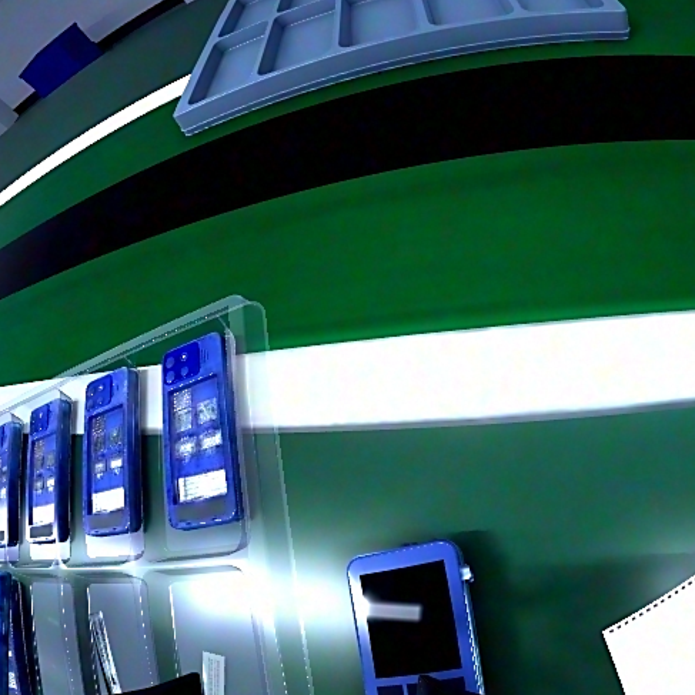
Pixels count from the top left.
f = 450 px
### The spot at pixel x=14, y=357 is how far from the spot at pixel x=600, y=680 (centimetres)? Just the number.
60.7

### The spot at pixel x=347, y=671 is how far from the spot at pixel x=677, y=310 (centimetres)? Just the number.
27.4

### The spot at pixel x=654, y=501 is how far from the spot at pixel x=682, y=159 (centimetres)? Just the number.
23.6

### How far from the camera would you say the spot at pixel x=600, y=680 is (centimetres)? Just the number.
15.6

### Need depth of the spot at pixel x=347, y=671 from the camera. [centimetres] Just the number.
20.0

